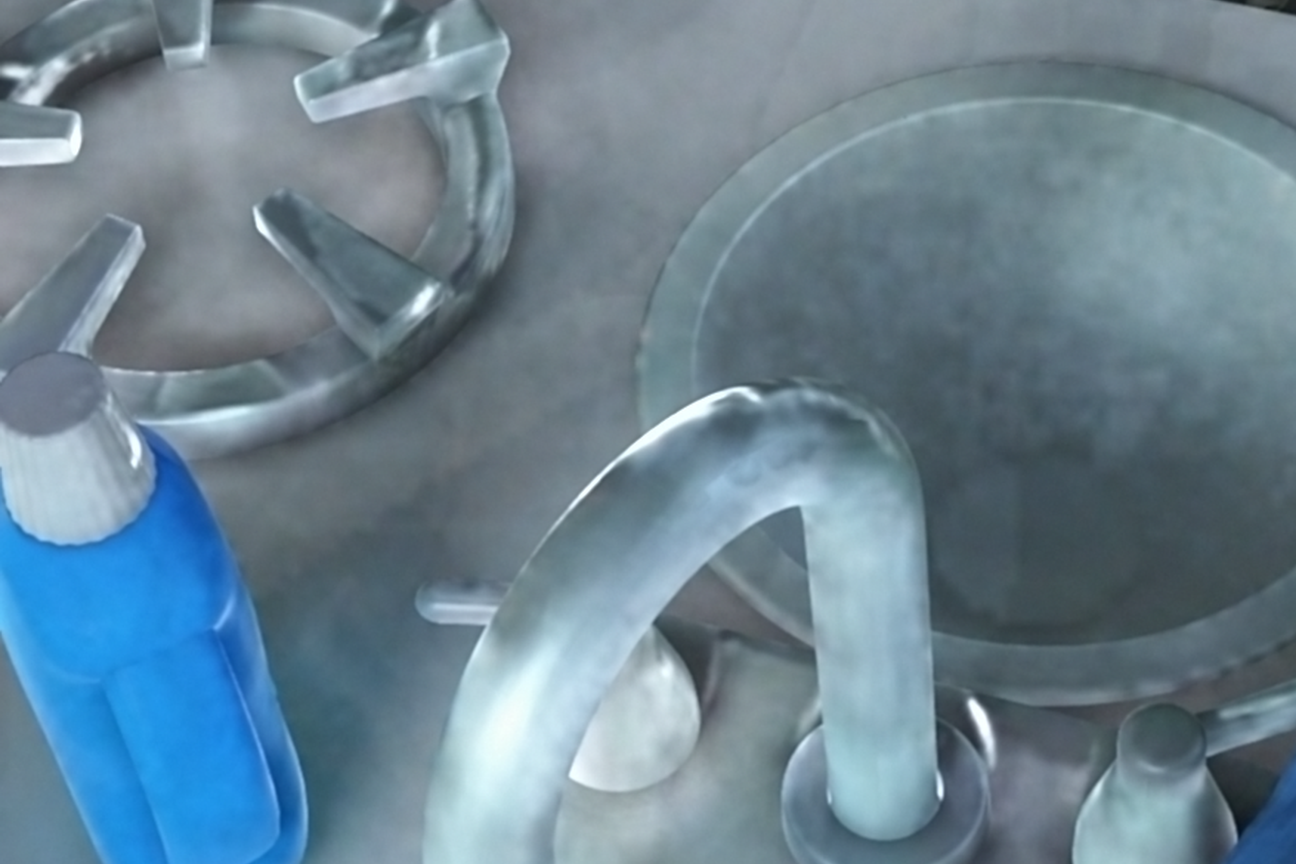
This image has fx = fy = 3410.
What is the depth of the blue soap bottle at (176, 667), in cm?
59.9
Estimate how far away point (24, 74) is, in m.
0.75
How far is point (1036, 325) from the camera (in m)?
0.77
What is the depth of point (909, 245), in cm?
76.1
